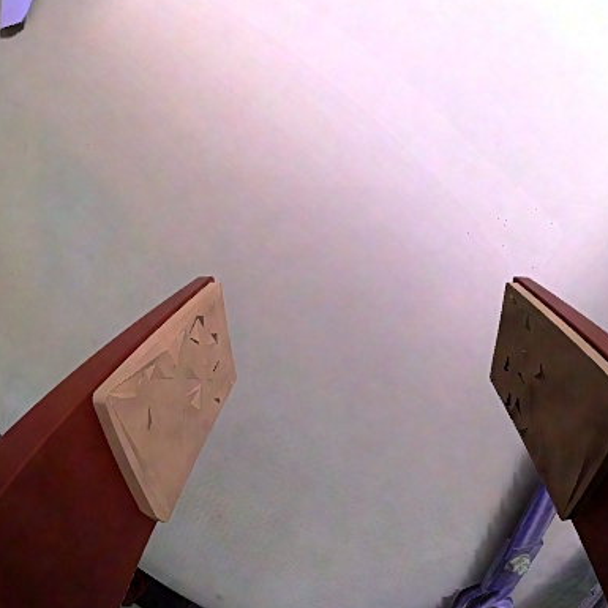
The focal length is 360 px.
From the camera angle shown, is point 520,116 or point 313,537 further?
point 313,537

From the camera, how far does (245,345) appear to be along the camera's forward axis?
0.142 metres

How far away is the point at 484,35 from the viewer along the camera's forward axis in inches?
3.92

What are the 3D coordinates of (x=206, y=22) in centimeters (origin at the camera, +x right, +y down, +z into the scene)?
(-4.5, -11.6, 11.5)

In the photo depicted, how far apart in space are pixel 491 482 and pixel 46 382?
0.801 ft

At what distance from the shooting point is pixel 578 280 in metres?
0.115

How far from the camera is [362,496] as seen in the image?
15.2 centimetres

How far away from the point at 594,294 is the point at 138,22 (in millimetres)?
234

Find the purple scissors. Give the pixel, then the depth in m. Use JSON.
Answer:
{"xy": [520, 556], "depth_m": 0.134}

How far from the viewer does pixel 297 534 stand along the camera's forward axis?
0.164 meters

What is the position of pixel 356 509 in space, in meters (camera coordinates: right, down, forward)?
(0.023, 0.100, 0.154)

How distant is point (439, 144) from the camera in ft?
0.373

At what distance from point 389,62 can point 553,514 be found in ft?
0.729

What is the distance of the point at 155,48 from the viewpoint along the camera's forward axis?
0.120 m

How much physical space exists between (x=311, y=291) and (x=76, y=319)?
118mm

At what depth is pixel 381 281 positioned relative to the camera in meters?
0.128

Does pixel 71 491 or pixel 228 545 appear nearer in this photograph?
pixel 71 491

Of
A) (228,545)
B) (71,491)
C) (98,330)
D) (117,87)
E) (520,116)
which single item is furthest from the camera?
(228,545)
